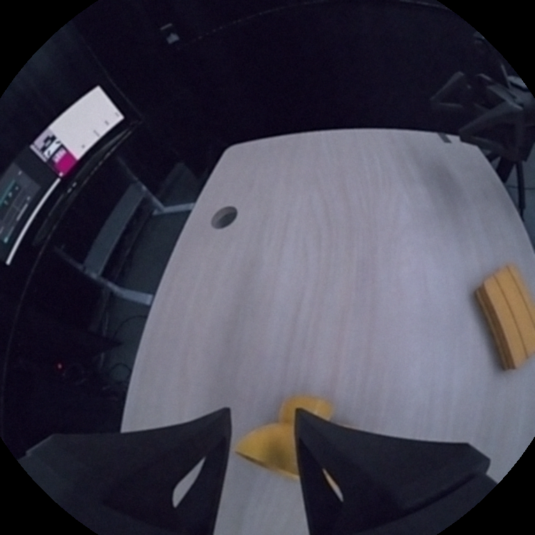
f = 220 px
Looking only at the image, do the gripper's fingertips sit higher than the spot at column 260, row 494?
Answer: yes
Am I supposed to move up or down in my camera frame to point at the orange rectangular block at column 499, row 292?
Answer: up
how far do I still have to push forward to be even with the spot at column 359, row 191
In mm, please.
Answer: 196
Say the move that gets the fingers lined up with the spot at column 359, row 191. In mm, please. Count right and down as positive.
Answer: 139, -197
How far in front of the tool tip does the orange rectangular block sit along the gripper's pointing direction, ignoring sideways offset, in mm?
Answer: 55
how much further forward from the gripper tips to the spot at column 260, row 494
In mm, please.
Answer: 76
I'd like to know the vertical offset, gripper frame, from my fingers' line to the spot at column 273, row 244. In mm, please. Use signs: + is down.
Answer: -115
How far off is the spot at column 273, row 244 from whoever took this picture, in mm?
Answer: 292
